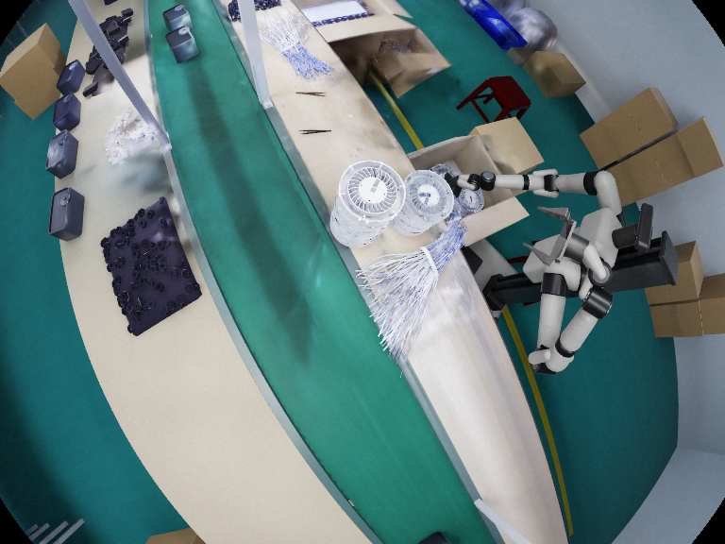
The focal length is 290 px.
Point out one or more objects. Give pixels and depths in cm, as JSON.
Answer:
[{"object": "red stool", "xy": [500, 86], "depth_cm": 155.2}, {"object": "stacked housing", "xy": [353, 175], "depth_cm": 66.4}, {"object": "round housing", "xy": [441, 196], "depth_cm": 79.9}]

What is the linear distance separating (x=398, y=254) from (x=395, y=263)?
0.104 ft

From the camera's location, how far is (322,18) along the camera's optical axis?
1.19m

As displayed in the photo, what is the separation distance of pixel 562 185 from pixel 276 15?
1.49 m

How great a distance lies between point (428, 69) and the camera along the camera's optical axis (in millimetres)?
1586

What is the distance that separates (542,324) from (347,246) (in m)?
0.63

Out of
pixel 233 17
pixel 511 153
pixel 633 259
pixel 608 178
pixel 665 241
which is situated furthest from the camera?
pixel 511 153

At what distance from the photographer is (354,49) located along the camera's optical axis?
54.10 inches

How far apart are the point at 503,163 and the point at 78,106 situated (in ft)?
6.85

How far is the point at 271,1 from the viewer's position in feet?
3.25

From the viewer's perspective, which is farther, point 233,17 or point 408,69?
point 408,69

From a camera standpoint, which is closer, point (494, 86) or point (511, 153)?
point (511, 153)

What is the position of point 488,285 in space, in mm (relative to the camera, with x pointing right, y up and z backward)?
(672, -73, -1472)

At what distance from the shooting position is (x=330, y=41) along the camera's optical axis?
3.489 feet

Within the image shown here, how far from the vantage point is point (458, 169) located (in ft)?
4.87

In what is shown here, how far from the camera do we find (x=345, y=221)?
2.341 ft

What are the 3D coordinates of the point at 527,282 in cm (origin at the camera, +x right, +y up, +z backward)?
(71.5, -4.7, -114.1)

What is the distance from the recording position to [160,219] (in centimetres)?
76.7
